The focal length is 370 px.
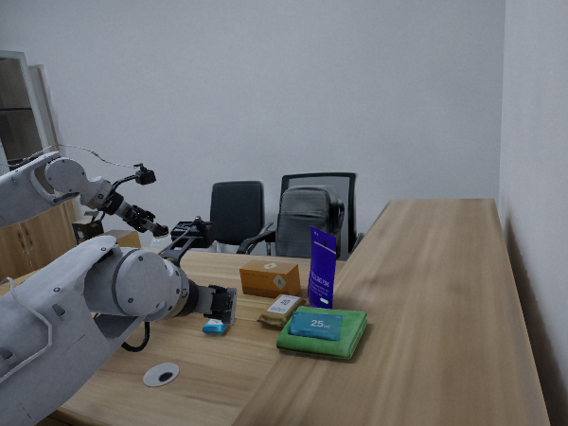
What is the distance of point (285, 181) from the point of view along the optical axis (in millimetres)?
2119

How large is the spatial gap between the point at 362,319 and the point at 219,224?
177.6 cm

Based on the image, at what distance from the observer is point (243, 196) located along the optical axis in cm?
241.4

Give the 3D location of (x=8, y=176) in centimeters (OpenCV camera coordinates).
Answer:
(-57.8, -7.6, 78.0)

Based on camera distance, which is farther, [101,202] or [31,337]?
[101,202]

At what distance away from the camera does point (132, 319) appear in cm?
42.3

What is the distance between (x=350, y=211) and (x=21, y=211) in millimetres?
1439

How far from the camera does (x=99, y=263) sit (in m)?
0.396

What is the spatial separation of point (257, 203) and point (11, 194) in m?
1.629

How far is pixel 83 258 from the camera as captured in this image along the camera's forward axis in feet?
1.222

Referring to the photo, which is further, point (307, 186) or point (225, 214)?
point (225, 214)

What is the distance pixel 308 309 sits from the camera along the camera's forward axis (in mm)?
888

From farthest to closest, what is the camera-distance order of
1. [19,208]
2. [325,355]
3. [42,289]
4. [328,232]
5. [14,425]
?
[328,232] → [19,208] → [325,355] → [42,289] → [14,425]

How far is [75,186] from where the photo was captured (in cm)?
82.2

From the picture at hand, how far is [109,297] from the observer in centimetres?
38.4

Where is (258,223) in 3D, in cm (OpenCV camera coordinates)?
(-15.7, 6.9, 235.0)

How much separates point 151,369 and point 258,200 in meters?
1.635
